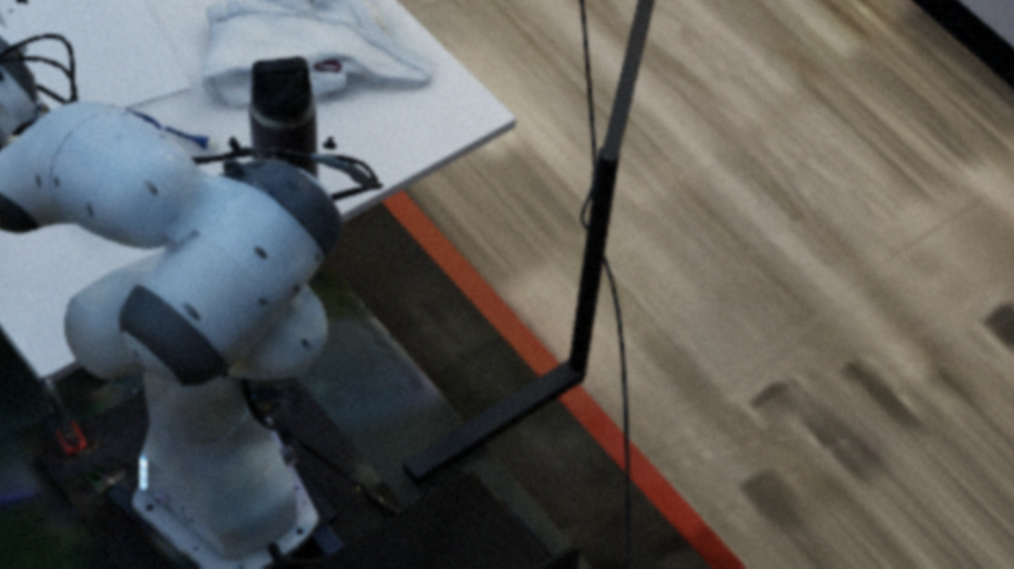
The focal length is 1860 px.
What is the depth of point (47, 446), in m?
2.209
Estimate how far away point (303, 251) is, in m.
1.611
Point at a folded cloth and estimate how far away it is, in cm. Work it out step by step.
Location: (346, 23)
Edge pixels: (210, 48), (401, 27)
Size in the image = √((401 - 210)² + (48 - 27)²) = 192 px
Physical size ≈ 28.1 cm
Depth = focal length × physical size / size in the image = 1860 × 28.1 / 192 = 272.2 cm
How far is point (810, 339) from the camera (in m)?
3.387
